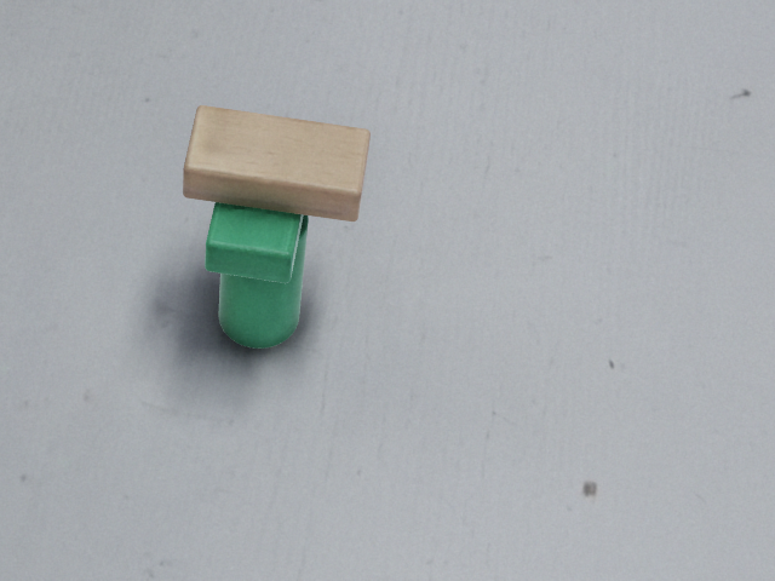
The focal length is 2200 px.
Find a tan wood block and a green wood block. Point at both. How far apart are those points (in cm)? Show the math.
Tan wood block: pixel (275, 164), depth ≈ 75.1 cm
Green wood block: pixel (253, 243), depth ≈ 75.0 cm
Difference in the image plane ≈ 2.8 cm
Depth difference = 75.1 - 75.0 = 0.1 cm
Total distance = √(difference in the image plane² + depth difference²) = √(2.8² + 0.1²) = 2.8 cm
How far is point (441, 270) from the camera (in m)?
0.851
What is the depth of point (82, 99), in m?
0.885
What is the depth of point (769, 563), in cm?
78.6
